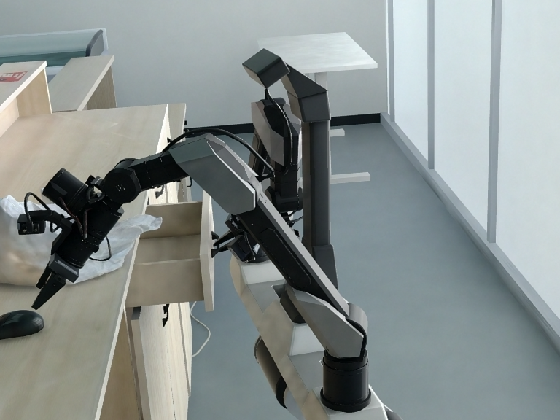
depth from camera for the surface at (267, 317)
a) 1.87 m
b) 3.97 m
a)
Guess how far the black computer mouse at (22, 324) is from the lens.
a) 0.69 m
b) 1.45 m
b)
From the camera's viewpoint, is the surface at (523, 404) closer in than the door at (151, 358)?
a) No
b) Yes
a)
